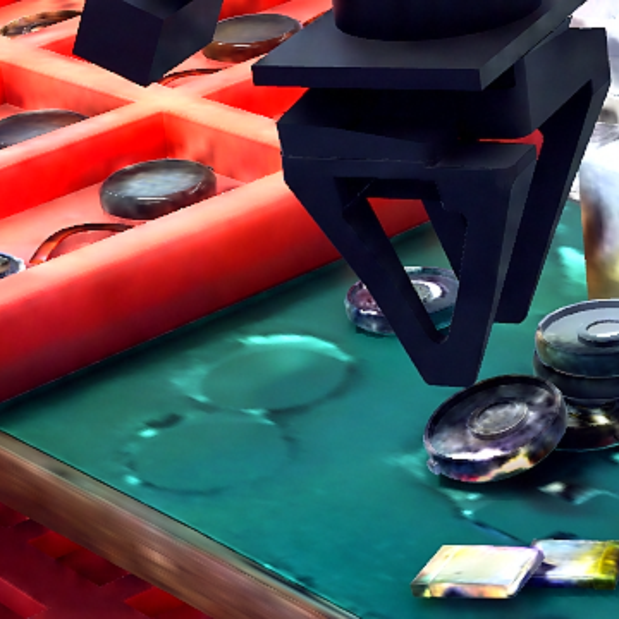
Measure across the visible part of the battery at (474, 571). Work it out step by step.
Real size ~ 3.4 cm
Edge pixels: (421, 570), (532, 573)
Size in the image = sqrt((532 - 421)**2 + (573 - 570)**2) = 111 px
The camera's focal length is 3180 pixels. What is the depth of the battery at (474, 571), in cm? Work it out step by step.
Distance from the camera = focal length * real size / size in the image = 3180 * 3.4 / 111 = 97.4 cm
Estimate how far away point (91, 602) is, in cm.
119.2
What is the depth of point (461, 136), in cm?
84.8
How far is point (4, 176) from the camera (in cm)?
119.2
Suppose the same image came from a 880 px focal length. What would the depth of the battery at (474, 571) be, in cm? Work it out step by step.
Distance from the camera = focal length * real size / size in the image = 880 * 3.4 / 111 = 27.0 cm
